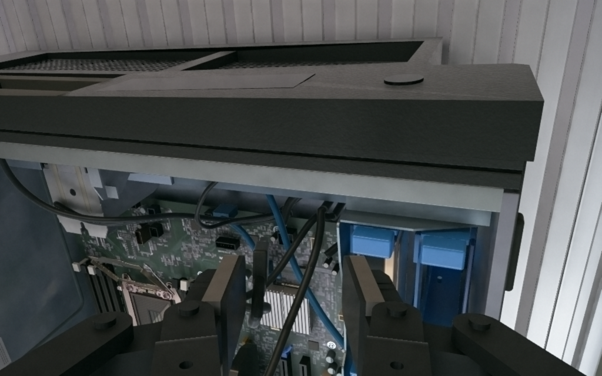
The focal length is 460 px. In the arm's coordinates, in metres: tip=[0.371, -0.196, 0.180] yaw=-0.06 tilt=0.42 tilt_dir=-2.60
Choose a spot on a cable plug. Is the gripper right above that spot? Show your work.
Cable plug: pixel (260, 269)
Spot straight below the gripper: (396, 116)
Error right in the picture ≈ -0.016 m
Error up in the picture ≈ -0.001 m
Picture right, in the arm's axes = (cos(yaw), sin(yaw)) = (cos(-0.06), sin(-0.06)) = (0.998, -0.060)
Picture up, in the arm's axes = (-sin(yaw), cos(yaw)) = (0.060, 0.998)
Move = error right · picture right + error up · picture up = -0.016 · (0.998, -0.060) + (-0.001) · (0.060, 0.998) = (-0.016, 0.000) m
New position = tip + move = (0.371, -0.196) + (-0.016, 0.000) = (0.355, -0.196) m
Length of the move = √((-0.016)² + 0.000²) = 0.016 m
Lined up (within 0.02 m)? 0.016 < 0.02, so yes
